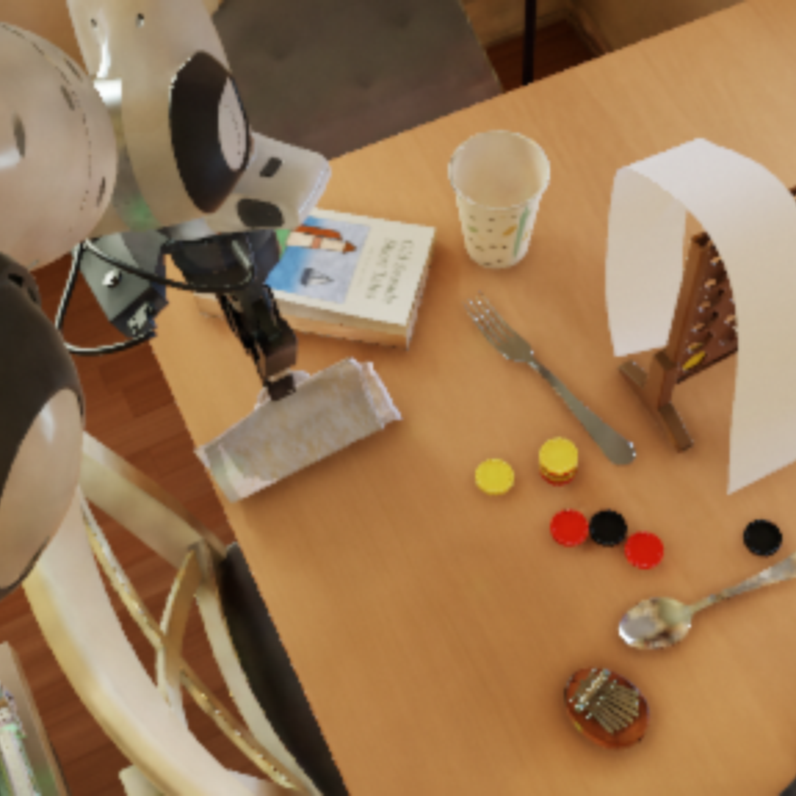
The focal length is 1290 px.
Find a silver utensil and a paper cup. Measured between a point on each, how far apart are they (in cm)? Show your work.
Silver utensil: pixel (598, 432), depth ≈ 112.2 cm
Paper cup: pixel (496, 164), depth ≈ 118.2 cm
Difference across the image ≈ 26.0 cm
Depth difference = 118.2 − 112.2 = 6.0 cm
Total distance = √(difference across the image² + depth difference²) = √(26.0² + 6.0²) = 26.7 cm
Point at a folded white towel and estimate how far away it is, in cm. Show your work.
Location: (319, 402)
Opposite edges: (204, 466), (378, 378)
Apparent size = √((378 − 204)² + (466 − 378)²) = 195 px
Actual size ≈ 16.0 cm
Depth = focal length × actual size / apparent size = 1290 × 16.0 / 195 = 105.8 cm
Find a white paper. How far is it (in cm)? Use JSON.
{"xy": [783, 352], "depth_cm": 98.4}
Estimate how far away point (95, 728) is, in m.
1.745
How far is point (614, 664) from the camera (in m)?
1.025
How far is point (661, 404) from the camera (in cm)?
111.1
